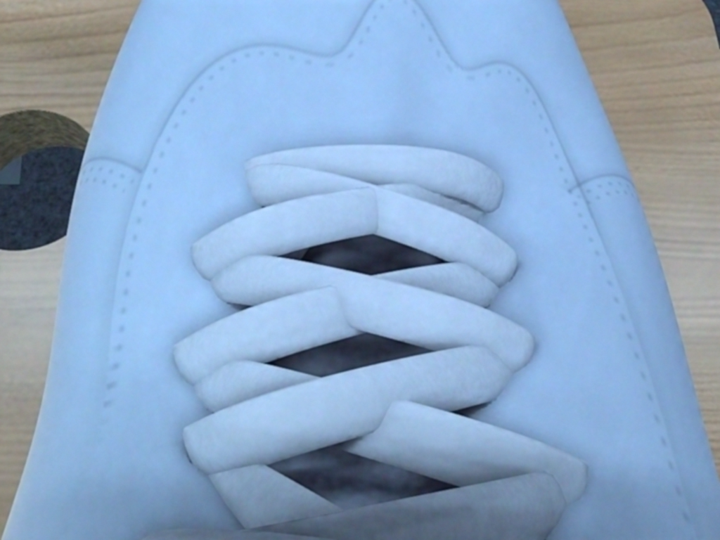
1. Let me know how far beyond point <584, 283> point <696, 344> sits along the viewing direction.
Point <696, 344> is more remote from the camera than point <584, 283> by 13.4 centimeters.
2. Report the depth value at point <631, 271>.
From the viewpoint of this photo, point <631, 271> is 9.0 centimeters away.
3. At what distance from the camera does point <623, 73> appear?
The distance between the lens and point <623, 73> is 24.8 centimeters.
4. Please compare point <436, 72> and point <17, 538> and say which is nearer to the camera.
Comparing point <436, 72> with point <17, 538>, the nearer to the camera is point <17, 538>.
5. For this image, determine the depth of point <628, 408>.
Point <628, 408> appears at a camera distance of 7.2 centimeters.
